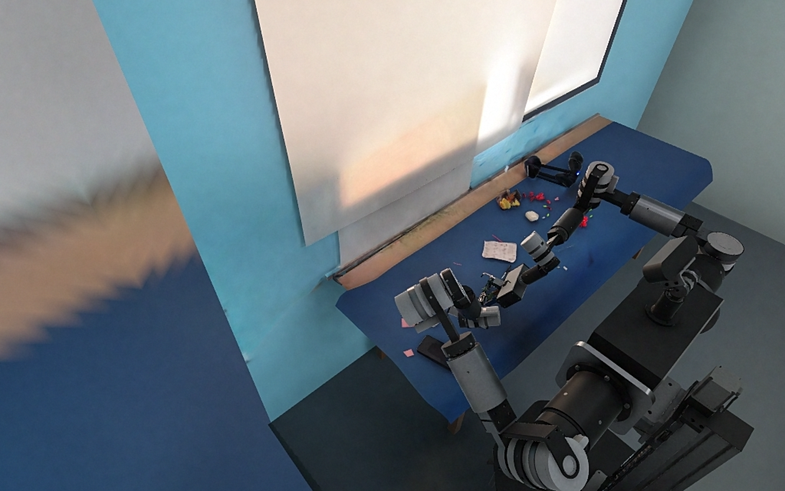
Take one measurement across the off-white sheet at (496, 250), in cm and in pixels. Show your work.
Actual size ≈ 13.2 cm
Endpoints: (483, 249), (515, 253)
Size in pixels = √((515 − 483)² + (253 − 249)²) = 32 px
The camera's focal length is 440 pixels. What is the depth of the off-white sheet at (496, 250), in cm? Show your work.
Depth = focal length × actual size / size in pixels = 440 × 13.2 / 32 = 181.5 cm
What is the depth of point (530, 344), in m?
1.606
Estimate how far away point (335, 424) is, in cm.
209.1
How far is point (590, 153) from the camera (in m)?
2.410
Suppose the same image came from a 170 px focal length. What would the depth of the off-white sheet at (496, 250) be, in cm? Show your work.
Depth = focal length × actual size / size in pixels = 170 × 13.2 / 32 = 70.1 cm
